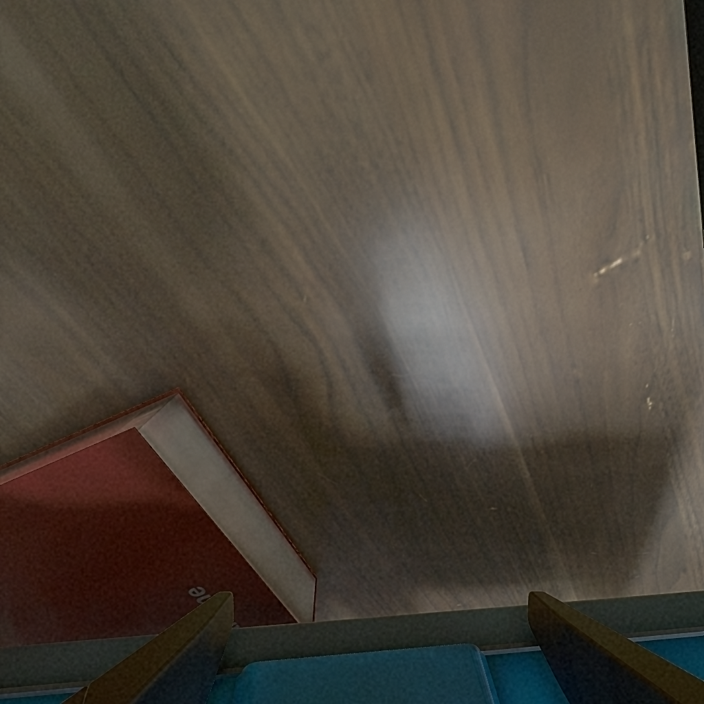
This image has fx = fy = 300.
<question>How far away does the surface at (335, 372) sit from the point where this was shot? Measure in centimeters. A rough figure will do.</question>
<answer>It's roughly 15 cm from the lens.</answer>
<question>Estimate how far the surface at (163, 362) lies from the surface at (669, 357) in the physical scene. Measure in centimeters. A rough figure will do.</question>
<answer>Around 26 cm.</answer>
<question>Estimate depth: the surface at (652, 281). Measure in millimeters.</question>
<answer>That's 140 mm.</answer>
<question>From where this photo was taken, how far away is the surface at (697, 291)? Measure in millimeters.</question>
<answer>Around 143 mm.</answer>
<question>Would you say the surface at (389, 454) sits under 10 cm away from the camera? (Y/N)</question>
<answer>N</answer>
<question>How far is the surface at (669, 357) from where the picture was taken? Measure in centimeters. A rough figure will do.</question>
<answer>15 cm.</answer>
